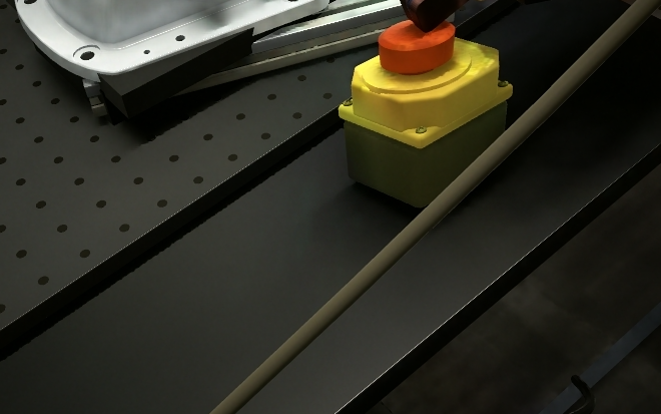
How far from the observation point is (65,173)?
1.648 ft

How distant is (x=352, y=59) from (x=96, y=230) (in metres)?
0.20

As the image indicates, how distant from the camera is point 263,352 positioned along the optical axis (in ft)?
1.42

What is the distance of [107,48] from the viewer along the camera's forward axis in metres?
0.51

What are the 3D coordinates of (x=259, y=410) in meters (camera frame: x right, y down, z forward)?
(-0.034, 0.099, 0.410)

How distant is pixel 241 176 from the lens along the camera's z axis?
0.50 meters

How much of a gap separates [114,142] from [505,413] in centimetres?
95.4

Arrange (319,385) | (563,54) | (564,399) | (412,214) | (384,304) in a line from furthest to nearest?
(564,399), (563,54), (412,214), (384,304), (319,385)

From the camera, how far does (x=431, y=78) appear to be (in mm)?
424

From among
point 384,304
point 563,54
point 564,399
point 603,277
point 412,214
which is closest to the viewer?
point 384,304

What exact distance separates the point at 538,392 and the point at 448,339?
0.94 m

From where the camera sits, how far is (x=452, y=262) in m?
0.46

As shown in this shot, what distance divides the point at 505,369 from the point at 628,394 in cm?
19.2

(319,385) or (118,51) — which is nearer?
(319,385)

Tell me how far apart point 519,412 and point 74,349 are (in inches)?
39.04

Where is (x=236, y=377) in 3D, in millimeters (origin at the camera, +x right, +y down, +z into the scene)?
(-47, 85, 423)

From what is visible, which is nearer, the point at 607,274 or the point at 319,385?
the point at 319,385

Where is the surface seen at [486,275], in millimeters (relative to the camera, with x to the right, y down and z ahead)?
(84, 37, 453)

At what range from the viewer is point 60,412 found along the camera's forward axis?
418 millimetres

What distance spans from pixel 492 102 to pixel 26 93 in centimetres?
30.8

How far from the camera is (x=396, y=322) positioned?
437 mm

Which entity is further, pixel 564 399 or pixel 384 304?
pixel 564 399

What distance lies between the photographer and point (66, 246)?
1.522 feet
